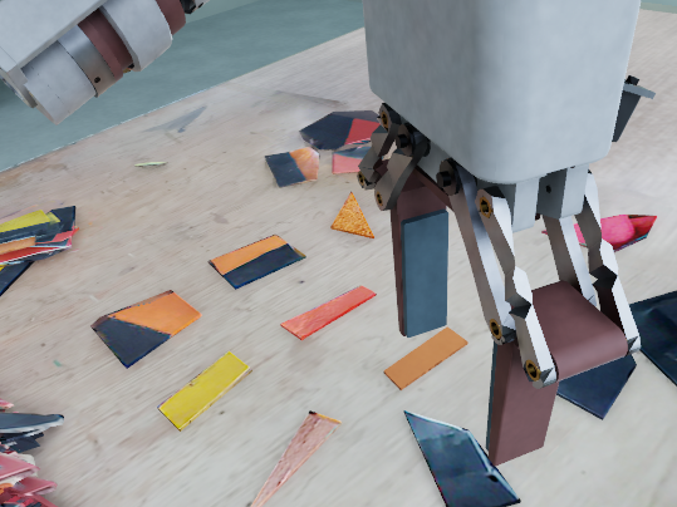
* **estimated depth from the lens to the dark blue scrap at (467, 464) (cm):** 29.9
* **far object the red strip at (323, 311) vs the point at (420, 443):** red strip at (323, 311)
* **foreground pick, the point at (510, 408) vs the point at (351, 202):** point at (510, 408)
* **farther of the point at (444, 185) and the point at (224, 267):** point at (224, 267)
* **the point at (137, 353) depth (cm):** 38.4
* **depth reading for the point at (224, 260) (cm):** 45.5
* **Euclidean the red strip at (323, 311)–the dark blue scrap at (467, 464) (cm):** 13.7
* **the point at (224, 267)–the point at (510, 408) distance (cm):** 27.8
